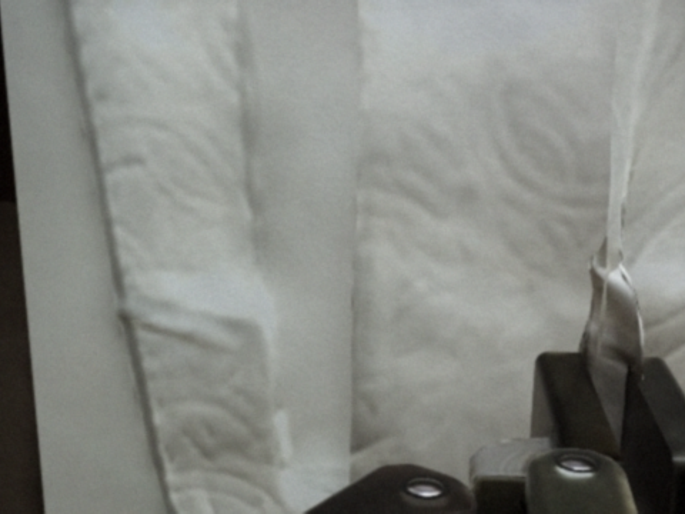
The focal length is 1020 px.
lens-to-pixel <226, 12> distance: 26.3 cm
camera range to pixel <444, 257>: 27.0 cm
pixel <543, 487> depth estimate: 11.4 cm
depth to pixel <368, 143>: 26.5 cm
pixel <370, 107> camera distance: 26.3 cm
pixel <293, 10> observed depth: 26.0 cm
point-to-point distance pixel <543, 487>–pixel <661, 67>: 7.1 cm
